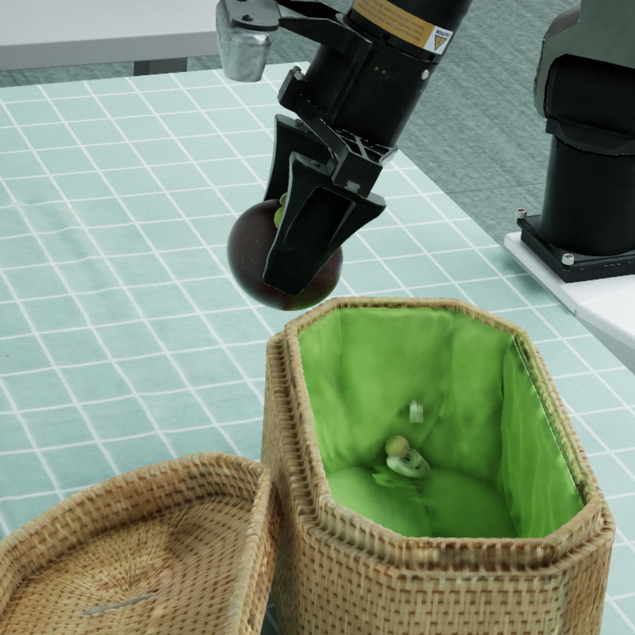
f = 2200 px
How far away does point x=7, y=560 sit from the point where this was shot, in metres? Leave out the unit.
1.19
How far back from the lens is point x=108, y=165, in metres? Leave out the unit.
1.71
What is the distance between the camera and point x=234, y=276, in metres? Leave out the unit.
1.20
What's the depth of point x=551, y=390 in this frame, in metres? Leave out the unit.
1.21
Can you measure point x=551, y=390 to point x=264, y=553, in metres? Leave out the unit.
0.21
